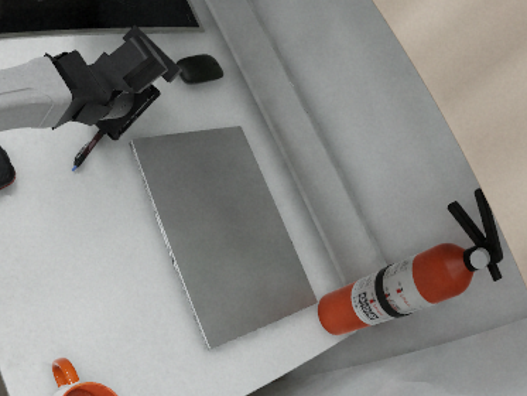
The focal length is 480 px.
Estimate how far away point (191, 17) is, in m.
1.001
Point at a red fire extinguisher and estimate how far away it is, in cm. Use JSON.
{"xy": [427, 272], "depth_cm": 63.3}
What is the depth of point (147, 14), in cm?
94.0
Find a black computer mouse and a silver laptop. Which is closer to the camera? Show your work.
Black computer mouse: pixel (204, 68), depth ≈ 91.4 cm
Silver laptop: pixel (252, 243), depth ≈ 79.9 cm
Comparison: 79.9 < 91.4
Closer to the camera: silver laptop
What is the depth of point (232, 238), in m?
0.785
